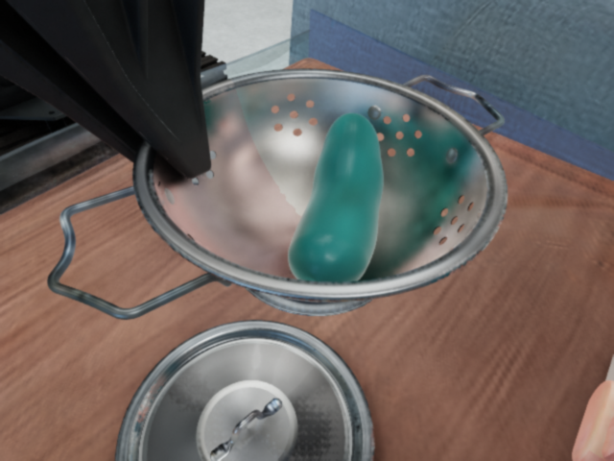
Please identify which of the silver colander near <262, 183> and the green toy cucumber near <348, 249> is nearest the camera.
the green toy cucumber

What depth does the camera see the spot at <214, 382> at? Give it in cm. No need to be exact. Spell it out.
eighteen centimetres

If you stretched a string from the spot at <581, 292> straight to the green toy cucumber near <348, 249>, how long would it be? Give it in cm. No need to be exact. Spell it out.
nineteen centimetres

